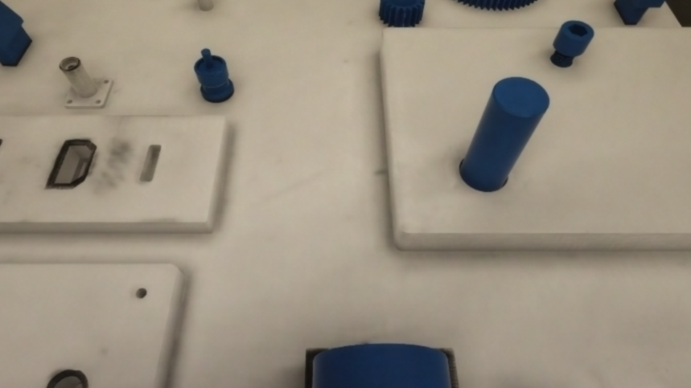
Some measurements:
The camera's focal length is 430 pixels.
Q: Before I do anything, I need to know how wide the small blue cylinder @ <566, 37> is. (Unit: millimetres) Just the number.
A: 13
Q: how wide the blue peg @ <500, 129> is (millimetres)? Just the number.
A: 15
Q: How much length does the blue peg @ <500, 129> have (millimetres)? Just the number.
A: 39
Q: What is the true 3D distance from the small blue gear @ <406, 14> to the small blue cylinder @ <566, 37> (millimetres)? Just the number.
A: 75
